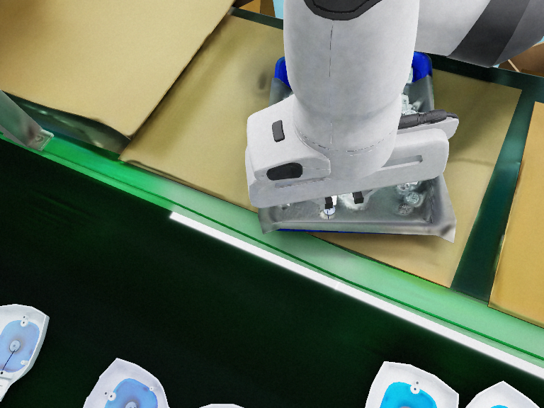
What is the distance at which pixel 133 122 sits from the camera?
0.663 metres

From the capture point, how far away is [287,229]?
0.553 m

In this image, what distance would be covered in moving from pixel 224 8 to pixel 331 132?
1.816 ft

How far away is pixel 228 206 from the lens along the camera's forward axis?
0.616m

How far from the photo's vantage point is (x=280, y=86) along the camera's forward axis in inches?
26.44

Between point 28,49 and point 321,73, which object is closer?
point 321,73

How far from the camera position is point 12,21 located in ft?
2.915

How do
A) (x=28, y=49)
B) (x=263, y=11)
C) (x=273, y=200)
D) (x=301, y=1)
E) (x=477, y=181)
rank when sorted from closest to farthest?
(x=301, y=1) → (x=273, y=200) → (x=477, y=181) → (x=28, y=49) → (x=263, y=11)

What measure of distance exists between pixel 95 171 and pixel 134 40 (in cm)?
26.4

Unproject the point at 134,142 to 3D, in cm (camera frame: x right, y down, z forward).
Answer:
(-22.7, -10.3, 69.3)

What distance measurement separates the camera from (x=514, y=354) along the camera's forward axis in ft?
1.586

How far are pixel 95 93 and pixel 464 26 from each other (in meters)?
0.622

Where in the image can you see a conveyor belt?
[227, 231]

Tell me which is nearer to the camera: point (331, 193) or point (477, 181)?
point (331, 193)

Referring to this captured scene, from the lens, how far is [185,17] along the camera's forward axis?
30.20 inches

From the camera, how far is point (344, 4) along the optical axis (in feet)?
0.737

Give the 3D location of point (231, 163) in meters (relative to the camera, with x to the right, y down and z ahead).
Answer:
(-0.063, -0.063, 0.647)

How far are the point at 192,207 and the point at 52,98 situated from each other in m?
0.364
